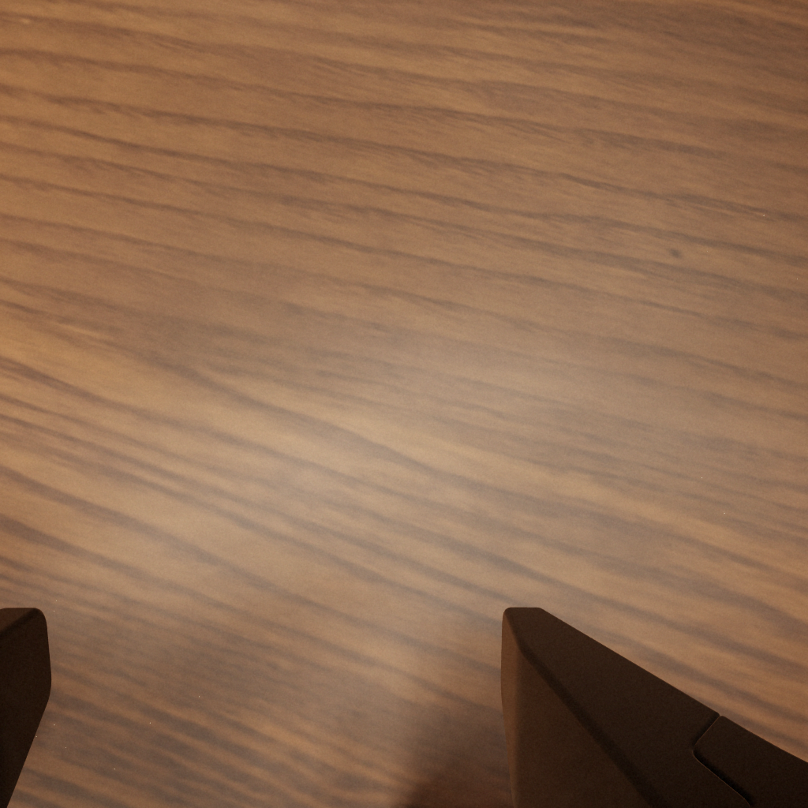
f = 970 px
1. In which lateral direction, left or right, does the point at (x=693, y=559) sit relative to the gripper?
Right, no doubt.
2. how much do we shift the wrist sideways to center the fingers on the point at (x=172, y=693)
(in millimeters)
Something like 34 millimeters left.
3. How far up or down in the gripper frame must the TCP shift to be aligned with the point at (x=172, y=693)? (in millimeters)
You need 54 millimeters down.
4. Is the point at (x=286, y=484) still farther away than 170 millimeters along the line the tool tip is pointing?
No.
